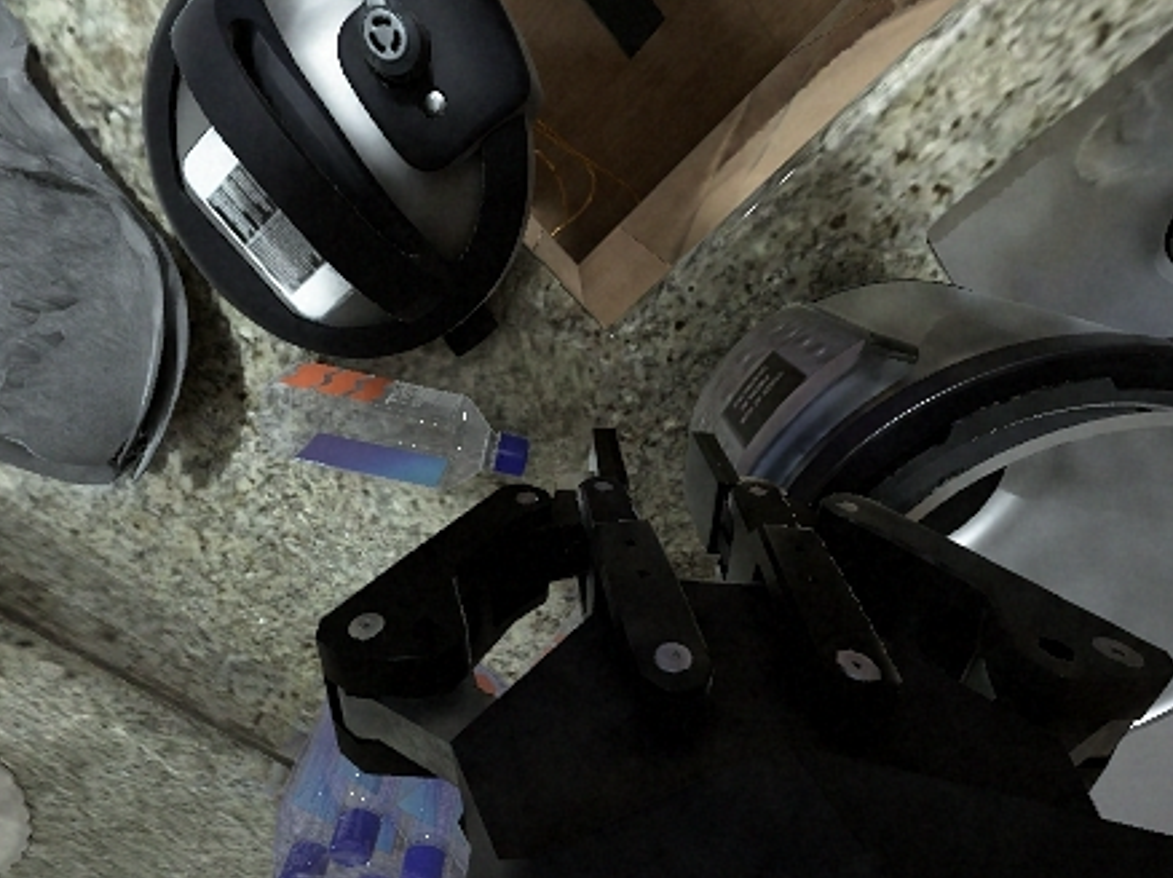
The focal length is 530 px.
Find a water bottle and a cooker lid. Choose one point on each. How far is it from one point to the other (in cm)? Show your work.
Water bottle: at (309, 410), depth: about 35.4 cm
Cooker lid: at (349, 137), depth: about 28.7 cm
Gap in the image plane: about 15.4 cm
Depth gap = 35.4 - 28.7 = 6.7 cm
Total distance = sqrt(gap in the image plane^2 + depth gap^2) = sqrt(15.4^2 + 6.7^2) = 16.8 cm
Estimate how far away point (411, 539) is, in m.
0.472
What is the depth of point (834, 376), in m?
0.235
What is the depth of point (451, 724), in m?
0.077
